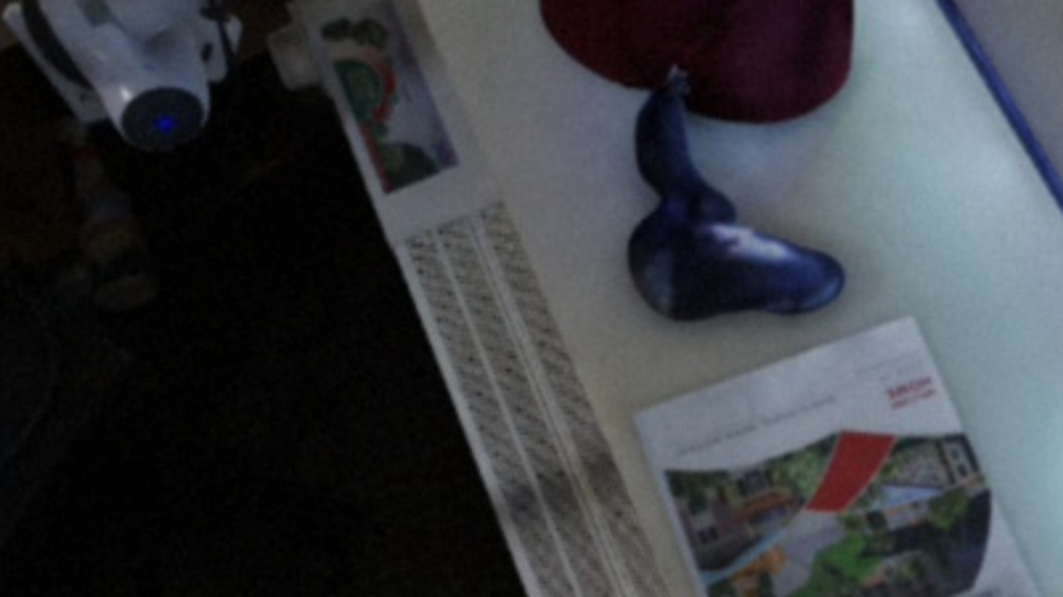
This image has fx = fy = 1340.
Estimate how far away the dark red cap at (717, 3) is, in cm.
112.7
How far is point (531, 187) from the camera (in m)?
1.069
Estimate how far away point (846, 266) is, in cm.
102.6
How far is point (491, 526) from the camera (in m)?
1.765
